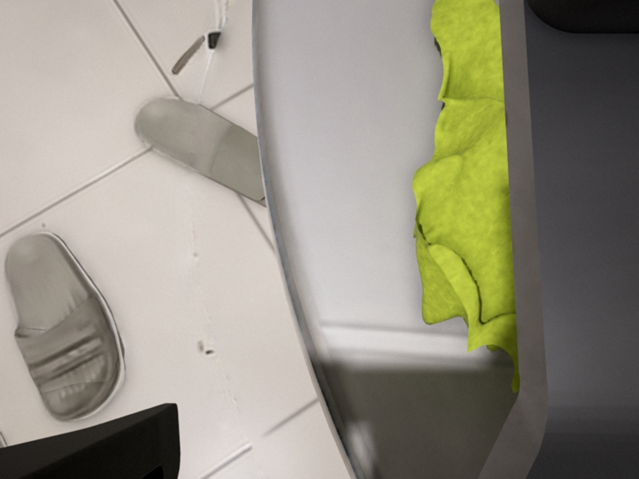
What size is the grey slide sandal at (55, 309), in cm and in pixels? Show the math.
Actual size ≈ 27.9 cm
Edge pixels: (25, 236), (98, 411)
Size in pixels = sqrt((98 - 25)^2 + (411 - 236)^2) = 190 px
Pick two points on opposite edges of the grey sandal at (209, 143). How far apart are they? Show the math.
Actual size ≈ 9.6 cm
Edge pixels: (195, 172), (223, 117)
Size in pixels = sqrt((223 - 195)^2 + (172 - 117)^2) = 62 px
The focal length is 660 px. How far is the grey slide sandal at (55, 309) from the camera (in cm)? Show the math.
Depth = focal length * actual size / size in pixels = 660 * 27.9 / 190 = 96.9 cm
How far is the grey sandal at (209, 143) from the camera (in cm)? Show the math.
Depth = focal length * actual size / size in pixels = 660 * 9.6 / 62 = 102.2 cm
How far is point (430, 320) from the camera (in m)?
0.230
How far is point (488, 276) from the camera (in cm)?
22.4
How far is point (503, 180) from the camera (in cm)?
21.8
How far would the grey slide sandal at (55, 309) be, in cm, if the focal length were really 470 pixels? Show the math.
Depth = focal length * actual size / size in pixels = 470 * 27.9 / 190 = 69.0 cm
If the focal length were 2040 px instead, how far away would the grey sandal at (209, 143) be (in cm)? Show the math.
Depth = focal length * actual size / size in pixels = 2040 * 9.6 / 62 = 315.9 cm
